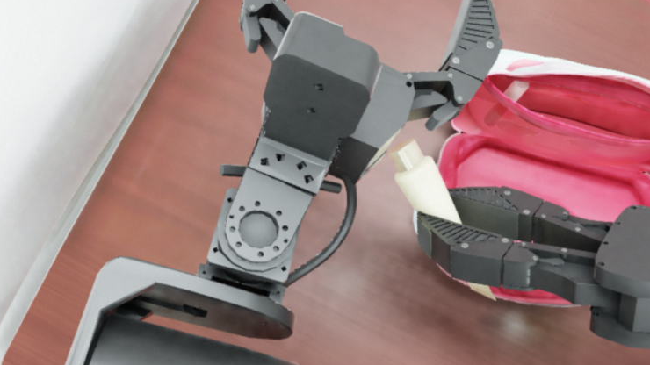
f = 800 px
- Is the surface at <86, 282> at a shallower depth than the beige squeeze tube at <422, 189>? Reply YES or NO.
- NO
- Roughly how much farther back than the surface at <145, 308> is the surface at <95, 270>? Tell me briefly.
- by 308mm
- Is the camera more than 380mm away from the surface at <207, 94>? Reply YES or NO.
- YES
